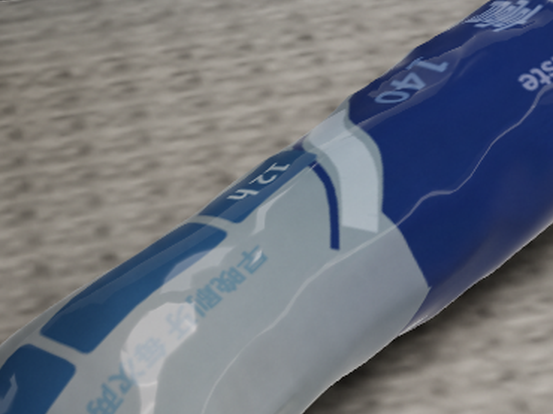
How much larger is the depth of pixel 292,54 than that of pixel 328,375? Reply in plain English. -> Along the depth axis, pixel 292,54 lies beyond pixel 328,375 by 9.3 cm.
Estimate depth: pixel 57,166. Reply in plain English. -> Pixel 57,166 sits 47.3 cm from the camera.
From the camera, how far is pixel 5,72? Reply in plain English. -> Along the camera's viewing axis, pixel 5,72 is 49.6 cm out.
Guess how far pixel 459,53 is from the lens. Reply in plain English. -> Pixel 459,53 lies at roughly 43.7 cm from the camera.
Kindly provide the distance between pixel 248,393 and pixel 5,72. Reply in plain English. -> In the real scene, pixel 248,393 and pixel 5,72 are separated by 12.4 cm, point to point.
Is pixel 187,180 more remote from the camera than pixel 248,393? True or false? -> true
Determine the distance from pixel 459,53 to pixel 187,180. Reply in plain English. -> A straight line from pixel 459,53 to pixel 187,180 would be 6.1 cm long.
